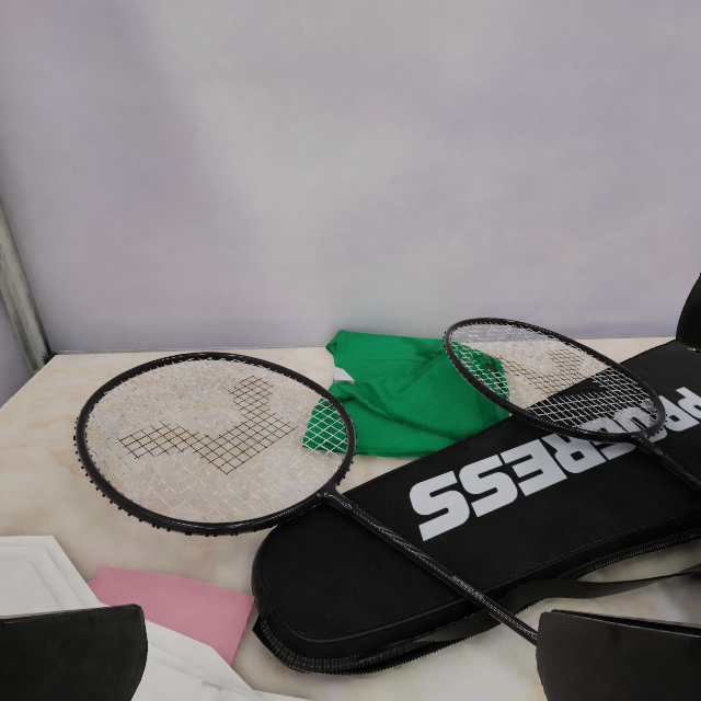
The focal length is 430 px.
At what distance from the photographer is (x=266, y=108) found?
1.605 feet

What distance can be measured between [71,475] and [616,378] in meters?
0.56

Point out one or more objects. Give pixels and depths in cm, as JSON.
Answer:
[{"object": "black badminton racket", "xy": [322, 496], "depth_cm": 30.3}, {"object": "pink cloth", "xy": [221, 608], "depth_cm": 26.6}]

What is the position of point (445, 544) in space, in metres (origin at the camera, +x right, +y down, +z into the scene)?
(0.063, 0.130, 0.288)

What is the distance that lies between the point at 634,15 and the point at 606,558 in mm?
566

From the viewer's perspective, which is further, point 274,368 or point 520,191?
point 520,191

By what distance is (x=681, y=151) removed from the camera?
554 millimetres

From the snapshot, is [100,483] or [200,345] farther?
[200,345]

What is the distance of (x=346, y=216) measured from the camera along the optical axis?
1.810 feet

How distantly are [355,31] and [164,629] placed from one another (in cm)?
55.9

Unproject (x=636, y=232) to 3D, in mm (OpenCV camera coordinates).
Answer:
(397, -163, 599)

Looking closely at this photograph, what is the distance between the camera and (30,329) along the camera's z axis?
0.57 metres

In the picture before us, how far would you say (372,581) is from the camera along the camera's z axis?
26.4 centimetres

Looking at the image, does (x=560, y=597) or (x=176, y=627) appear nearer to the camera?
(x=176, y=627)

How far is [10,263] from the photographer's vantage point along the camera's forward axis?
0.52 metres

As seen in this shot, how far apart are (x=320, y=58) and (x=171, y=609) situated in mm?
526

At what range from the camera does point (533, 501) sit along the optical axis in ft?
1.07

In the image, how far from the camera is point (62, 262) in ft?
1.79
